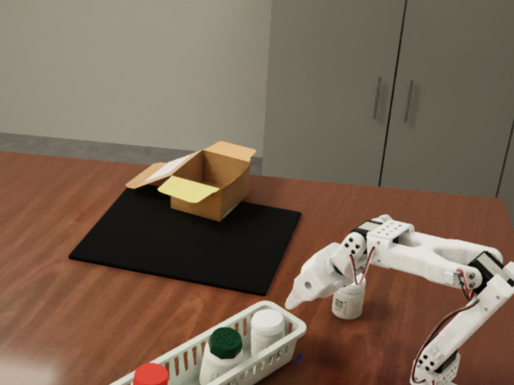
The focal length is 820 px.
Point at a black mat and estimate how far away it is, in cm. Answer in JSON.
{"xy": [184, 254], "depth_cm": 122.0}
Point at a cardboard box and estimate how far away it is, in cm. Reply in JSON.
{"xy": [213, 173], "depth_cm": 139.6}
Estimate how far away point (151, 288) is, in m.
1.151
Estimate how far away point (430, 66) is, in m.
2.546
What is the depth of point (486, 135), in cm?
266.8
